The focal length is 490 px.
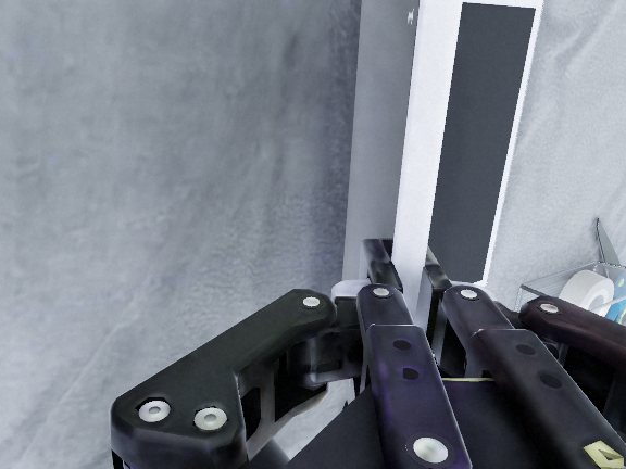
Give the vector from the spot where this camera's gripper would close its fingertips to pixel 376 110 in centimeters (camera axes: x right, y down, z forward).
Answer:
(-0.5, -5.6, 0.4)

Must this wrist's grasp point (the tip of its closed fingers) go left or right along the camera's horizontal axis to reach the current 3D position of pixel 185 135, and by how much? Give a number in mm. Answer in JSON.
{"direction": "left", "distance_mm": 82}

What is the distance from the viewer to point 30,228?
189 millimetres

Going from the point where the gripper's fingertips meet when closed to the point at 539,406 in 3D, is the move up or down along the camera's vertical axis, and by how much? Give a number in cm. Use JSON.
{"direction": "down", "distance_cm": 1.8}

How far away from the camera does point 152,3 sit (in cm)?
18.5

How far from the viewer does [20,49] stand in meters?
0.17

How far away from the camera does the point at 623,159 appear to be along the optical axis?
414 millimetres

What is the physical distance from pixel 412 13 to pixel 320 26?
10.6 centimetres

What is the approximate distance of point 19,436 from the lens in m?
0.21

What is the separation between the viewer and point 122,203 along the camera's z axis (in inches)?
8.05

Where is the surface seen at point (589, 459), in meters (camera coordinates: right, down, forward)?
(0.040, 0.033, 0.072)

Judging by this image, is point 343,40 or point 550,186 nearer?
point 343,40

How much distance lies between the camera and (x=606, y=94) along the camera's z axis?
1.206ft

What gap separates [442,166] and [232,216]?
12.9cm

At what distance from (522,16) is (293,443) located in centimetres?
29.0

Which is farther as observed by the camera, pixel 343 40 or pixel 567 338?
pixel 343 40

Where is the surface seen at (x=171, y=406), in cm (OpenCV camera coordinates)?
(-2.4, 3.0, 8.4)

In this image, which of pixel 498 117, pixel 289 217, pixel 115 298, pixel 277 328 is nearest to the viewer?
pixel 277 328

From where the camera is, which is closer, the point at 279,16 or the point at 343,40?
the point at 279,16

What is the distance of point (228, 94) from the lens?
0.21 meters

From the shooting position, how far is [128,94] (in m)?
0.19

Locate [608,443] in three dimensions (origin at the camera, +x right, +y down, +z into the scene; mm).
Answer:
(45, 32, 75)

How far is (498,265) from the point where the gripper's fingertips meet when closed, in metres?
0.23

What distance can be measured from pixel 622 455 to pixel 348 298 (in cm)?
7.2

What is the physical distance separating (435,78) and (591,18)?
10.79 inches

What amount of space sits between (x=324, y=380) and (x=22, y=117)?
0.466ft

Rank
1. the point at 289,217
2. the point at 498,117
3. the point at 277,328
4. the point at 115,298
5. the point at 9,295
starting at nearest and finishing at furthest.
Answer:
1. the point at 277,328
2. the point at 9,295
3. the point at 115,298
4. the point at 289,217
5. the point at 498,117
